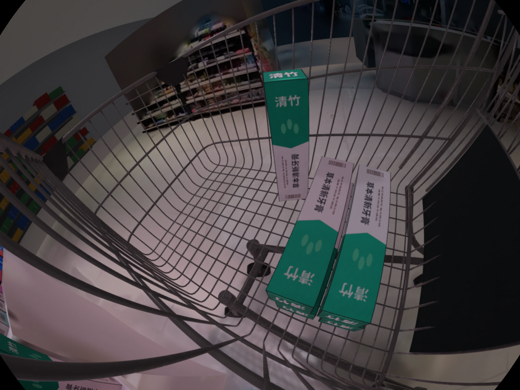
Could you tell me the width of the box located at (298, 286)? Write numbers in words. Two inches.
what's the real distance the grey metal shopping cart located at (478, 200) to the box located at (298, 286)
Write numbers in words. Ten inches.
